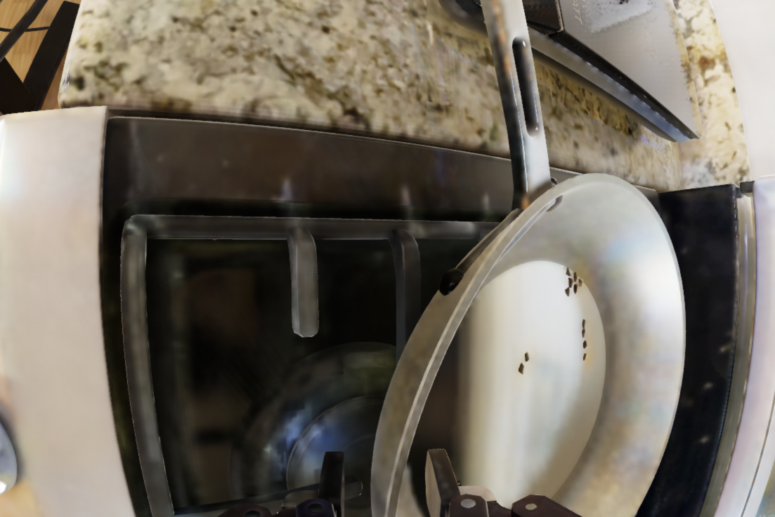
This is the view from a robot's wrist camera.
Would the spot at (430, 257) remain out ahead of the end effector after it moves 5 cm forward? Reply YES or NO.
=> YES
how far the spot at (202, 44) from gripper fingers
=> 20.3 cm
How far forward, along the gripper's axis, is the spot at (663, 257) from the tips of the jaws?
=> 7.6 cm
Lining up with the spot at (663, 257) — what's the left/right and up/down move for the gripper?
=> 19.3 cm right / 8.2 cm up
Q: in the gripper's own frame, how should the end effector translate to align with the spot at (430, 257)?
=> 3.1 cm right / 8.5 cm up
